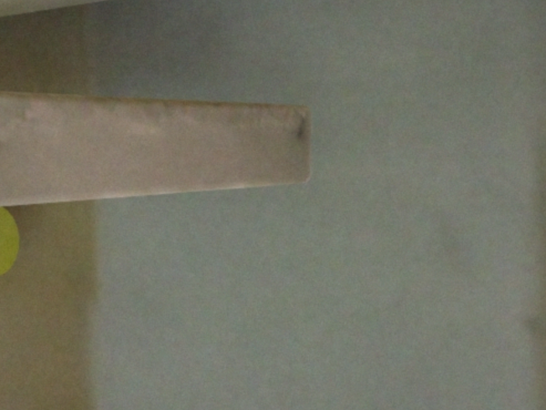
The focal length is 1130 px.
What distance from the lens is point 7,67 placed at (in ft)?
1.34

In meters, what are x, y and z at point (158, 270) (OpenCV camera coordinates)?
(-0.038, 0.022, 0.376)

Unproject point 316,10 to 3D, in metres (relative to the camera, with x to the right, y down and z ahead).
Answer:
(0.013, -0.058, 0.344)

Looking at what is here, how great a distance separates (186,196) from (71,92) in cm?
6.0

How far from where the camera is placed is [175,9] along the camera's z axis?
0.37m

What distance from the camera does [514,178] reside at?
314 mm

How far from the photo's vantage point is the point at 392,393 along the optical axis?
0.33 meters

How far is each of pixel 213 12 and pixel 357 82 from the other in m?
0.06

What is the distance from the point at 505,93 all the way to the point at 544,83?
1.1cm

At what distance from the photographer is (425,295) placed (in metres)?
0.33

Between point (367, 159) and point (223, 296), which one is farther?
point (223, 296)

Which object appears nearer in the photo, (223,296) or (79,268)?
(223,296)

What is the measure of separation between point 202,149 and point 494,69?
0.445 feet

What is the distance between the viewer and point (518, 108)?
31.3 cm

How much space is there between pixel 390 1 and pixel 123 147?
0.541 feet

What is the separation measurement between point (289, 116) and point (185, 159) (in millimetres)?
39

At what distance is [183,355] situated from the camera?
0.37 m

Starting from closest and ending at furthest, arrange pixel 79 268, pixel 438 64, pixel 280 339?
1. pixel 438 64
2. pixel 280 339
3. pixel 79 268

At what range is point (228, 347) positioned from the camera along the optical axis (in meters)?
0.36

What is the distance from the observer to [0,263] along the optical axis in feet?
1.13

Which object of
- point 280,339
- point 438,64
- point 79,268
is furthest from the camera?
point 79,268

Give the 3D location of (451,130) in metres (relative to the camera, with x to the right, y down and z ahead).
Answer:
(0.050, -0.021, 0.323)
